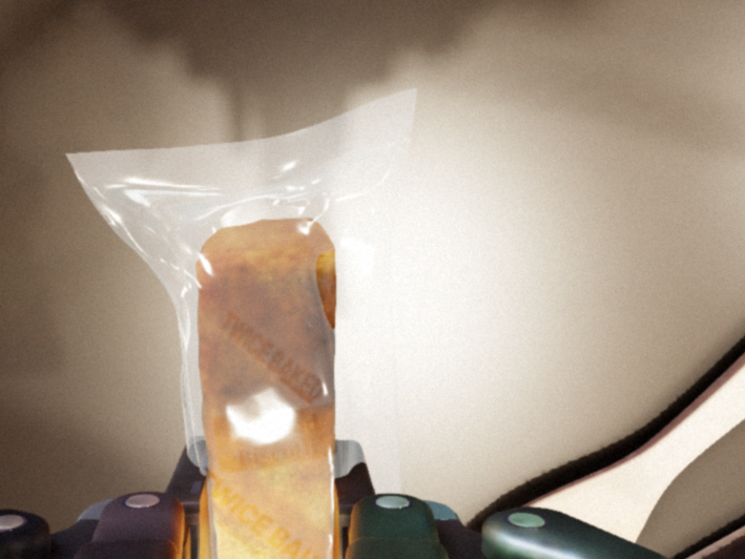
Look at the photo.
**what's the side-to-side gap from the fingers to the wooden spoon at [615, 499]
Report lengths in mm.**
Right: 114mm.

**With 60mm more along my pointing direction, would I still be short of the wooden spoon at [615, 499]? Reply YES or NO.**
YES.

